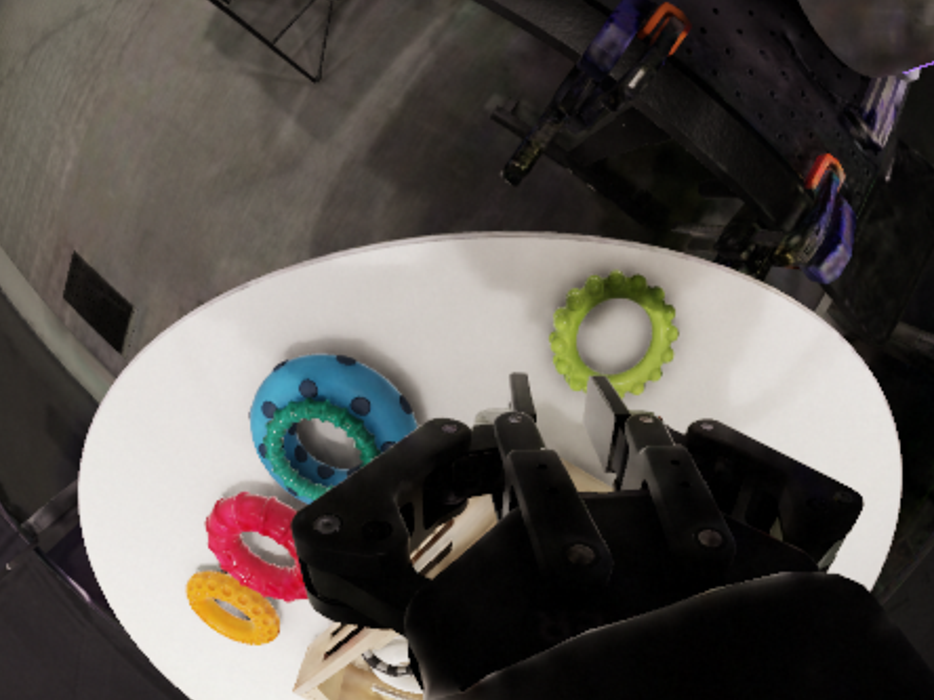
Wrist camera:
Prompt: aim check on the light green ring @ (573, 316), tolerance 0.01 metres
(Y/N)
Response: N

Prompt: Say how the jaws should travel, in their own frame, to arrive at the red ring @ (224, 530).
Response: Shift 0.194 metres to the left, 0.121 metres down and 0.027 metres forward.

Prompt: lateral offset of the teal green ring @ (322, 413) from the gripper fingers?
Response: My estimate is 0.104 metres to the left.

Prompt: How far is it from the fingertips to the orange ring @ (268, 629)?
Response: The fingertips are 0.314 metres from the orange ring @ (268, 629).

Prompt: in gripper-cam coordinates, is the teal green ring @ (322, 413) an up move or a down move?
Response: The gripper should go down.

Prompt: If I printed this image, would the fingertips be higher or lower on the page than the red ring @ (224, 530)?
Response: In the image, the fingertips appear higher than the red ring @ (224, 530).

